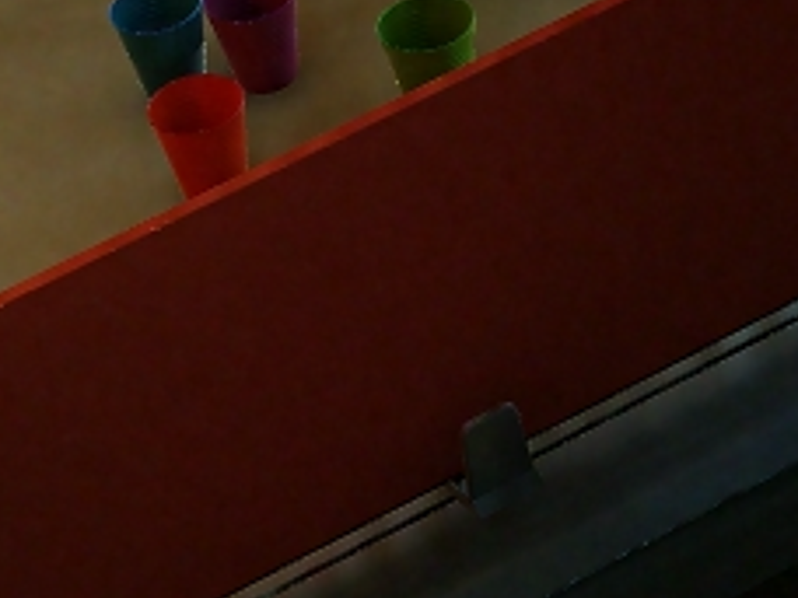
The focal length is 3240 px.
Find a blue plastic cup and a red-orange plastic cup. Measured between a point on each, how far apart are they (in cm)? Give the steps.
Blue plastic cup: pixel (141, 26), depth ≈ 265.5 cm
Red-orange plastic cup: pixel (211, 124), depth ≈ 254.1 cm
Difference across the image ≈ 9.3 cm
Depth difference = 265.5 − 254.1 = 11.4 cm
Distance = √(difference across the image² + depth difference²) = √(9.3² + 11.4²) = 14.7 cm
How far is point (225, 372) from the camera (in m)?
1.984
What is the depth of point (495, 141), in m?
1.989
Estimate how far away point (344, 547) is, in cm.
212.9
